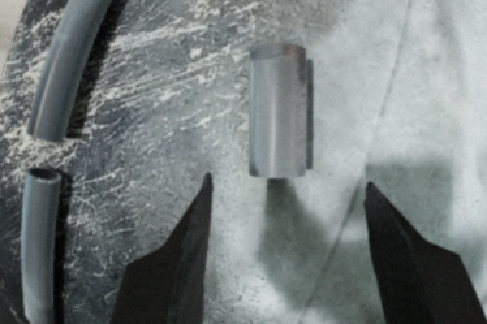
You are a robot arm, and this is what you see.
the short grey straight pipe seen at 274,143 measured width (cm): 2.4
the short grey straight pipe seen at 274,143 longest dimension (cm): 5.3
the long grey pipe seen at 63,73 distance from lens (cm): 11.3
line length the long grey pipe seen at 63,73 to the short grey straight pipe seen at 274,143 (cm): 10.5
